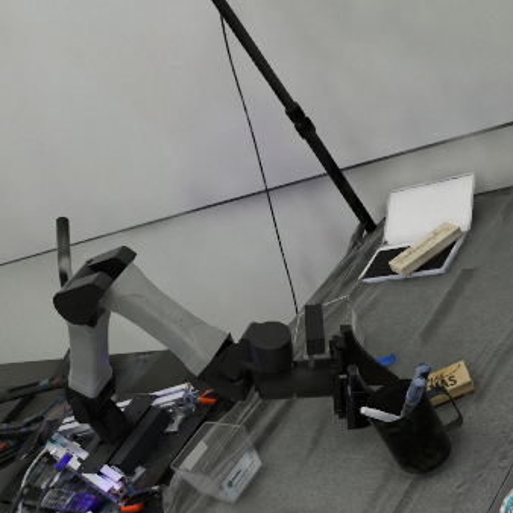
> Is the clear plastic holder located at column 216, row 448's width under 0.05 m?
no
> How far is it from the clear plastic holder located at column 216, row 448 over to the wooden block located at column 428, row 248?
0.5 m
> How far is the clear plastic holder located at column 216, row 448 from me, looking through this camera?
1.3 m
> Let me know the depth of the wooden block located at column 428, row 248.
1.4 m
